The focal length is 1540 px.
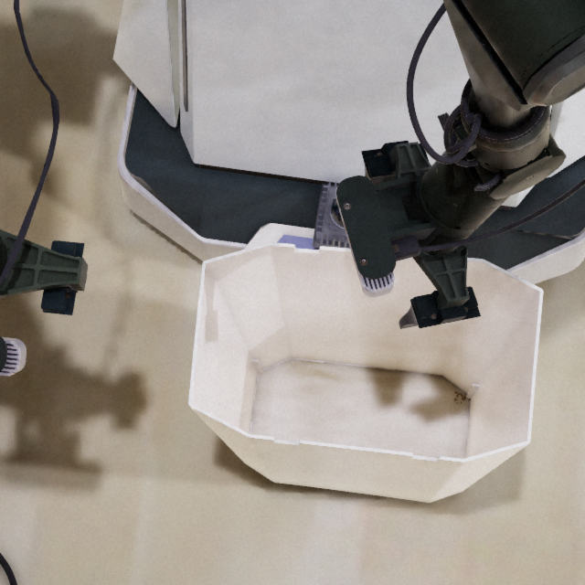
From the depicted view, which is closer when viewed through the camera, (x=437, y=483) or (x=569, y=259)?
(x=437, y=483)

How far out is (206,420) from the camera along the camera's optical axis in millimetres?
1410

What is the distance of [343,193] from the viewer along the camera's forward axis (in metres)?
1.143

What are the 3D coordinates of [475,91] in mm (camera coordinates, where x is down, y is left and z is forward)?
(-123, -112, 941)

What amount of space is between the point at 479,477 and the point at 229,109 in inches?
18.21

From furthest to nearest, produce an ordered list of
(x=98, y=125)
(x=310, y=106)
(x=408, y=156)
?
(x=98, y=125), (x=310, y=106), (x=408, y=156)

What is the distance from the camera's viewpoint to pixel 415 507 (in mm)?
1788

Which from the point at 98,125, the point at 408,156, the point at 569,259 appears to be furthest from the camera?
the point at 98,125

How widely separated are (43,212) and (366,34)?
657mm

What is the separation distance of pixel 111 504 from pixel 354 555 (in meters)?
0.290

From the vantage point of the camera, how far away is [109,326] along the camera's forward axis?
1.852 m

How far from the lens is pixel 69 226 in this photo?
1.885m

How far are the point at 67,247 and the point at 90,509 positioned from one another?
740 millimetres

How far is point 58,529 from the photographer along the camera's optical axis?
5.881 feet

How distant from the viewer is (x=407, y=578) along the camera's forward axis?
176.8 centimetres

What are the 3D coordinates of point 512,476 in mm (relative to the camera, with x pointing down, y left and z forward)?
(215, -257, 1794)

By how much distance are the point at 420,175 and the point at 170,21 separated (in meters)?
0.437

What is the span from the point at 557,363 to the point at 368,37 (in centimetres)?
60.6

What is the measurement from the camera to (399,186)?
115.0cm

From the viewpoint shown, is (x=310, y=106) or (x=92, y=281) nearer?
(x=310, y=106)

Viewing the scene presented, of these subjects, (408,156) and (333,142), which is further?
(333,142)

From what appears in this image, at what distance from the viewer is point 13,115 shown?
6.311ft

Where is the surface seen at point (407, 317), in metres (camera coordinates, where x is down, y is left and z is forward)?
(0.020, -0.092, 1.227)
